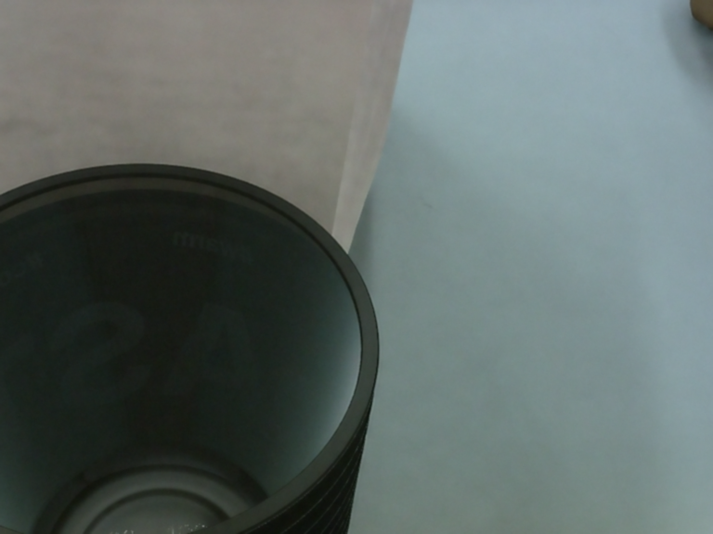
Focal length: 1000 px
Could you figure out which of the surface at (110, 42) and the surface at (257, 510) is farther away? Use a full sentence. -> Between the surface at (110, 42) and the surface at (257, 510), the more distant from the lens is the surface at (110, 42).
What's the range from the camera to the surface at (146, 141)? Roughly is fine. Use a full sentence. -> The z-distance from the camera to the surface at (146, 141) is 25 centimeters.
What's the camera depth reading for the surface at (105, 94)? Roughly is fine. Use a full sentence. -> The distance from the camera to the surface at (105, 94) is 24 centimeters.
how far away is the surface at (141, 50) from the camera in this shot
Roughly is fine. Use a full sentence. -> From the lens, the surface at (141, 50) is about 23 centimeters away.
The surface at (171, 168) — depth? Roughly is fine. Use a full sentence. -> The z-distance from the camera to the surface at (171, 168) is 21 centimeters.
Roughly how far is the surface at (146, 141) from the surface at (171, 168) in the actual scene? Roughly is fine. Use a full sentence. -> The distance from the surface at (146, 141) to the surface at (171, 168) is 4 centimeters.
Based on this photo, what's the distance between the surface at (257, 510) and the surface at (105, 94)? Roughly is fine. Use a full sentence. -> A straight line from the surface at (257, 510) to the surface at (105, 94) would be 12 centimeters long.
